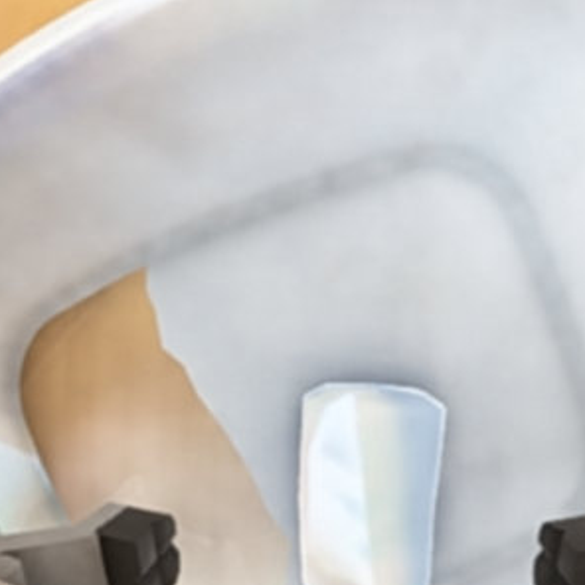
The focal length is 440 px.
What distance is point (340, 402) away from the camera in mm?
147

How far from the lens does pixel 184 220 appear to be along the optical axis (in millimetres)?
178

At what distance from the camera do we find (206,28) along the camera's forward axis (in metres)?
0.092

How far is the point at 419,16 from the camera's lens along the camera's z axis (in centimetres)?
10.6

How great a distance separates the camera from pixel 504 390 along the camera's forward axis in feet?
0.567

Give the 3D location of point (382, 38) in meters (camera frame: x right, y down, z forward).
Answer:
(0.024, -0.074, 0.112)

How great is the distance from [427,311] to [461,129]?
7.7cm

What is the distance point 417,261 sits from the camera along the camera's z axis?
17.9 cm

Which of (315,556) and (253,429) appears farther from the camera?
(253,429)

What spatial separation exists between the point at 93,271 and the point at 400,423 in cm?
14.2

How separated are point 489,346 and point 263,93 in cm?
13.5

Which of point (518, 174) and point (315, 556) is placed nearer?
point (315, 556)

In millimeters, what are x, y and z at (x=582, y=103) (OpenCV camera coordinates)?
(97, -66, 118)

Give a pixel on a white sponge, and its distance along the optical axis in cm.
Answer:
(352, 554), 14.1 cm

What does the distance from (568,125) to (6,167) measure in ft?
0.603

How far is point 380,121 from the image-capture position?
0.504 ft

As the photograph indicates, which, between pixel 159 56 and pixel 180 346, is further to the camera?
pixel 180 346

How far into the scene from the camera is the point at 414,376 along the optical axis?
6.93 inches
